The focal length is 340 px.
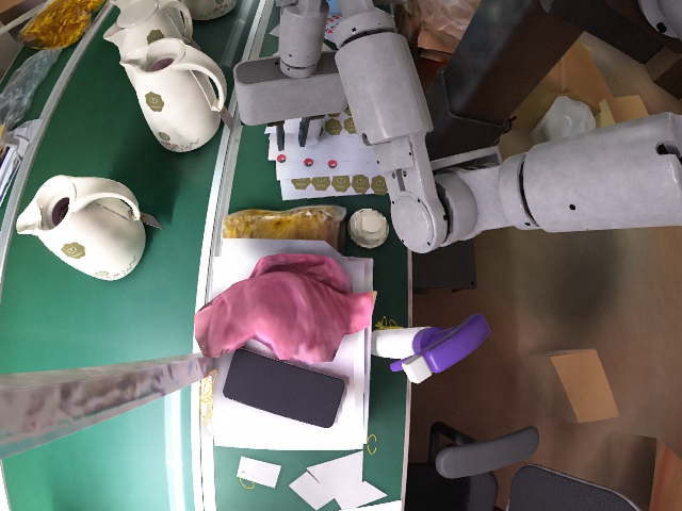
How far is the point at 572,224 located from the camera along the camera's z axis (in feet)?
0.673

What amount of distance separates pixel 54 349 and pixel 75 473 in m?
0.251

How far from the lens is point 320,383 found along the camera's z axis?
1.425 ft

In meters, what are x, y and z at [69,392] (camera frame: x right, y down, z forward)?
(-0.150, 0.076, 0.136)

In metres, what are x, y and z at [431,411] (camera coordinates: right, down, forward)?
(0.369, 0.640, 1.265)

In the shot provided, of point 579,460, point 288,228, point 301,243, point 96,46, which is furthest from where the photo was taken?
point 579,460

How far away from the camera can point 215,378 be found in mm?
427

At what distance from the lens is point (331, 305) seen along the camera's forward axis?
43.1cm

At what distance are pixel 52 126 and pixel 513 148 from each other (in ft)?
6.505

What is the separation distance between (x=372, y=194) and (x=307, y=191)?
12.1cm

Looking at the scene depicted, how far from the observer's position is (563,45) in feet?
1.193

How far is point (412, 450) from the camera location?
121.6cm

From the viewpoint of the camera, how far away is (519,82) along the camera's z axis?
1.521 ft

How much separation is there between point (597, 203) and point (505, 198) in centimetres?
8.1

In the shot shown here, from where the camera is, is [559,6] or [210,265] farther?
[210,265]

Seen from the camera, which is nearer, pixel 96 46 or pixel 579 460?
pixel 96 46

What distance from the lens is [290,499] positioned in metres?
0.476
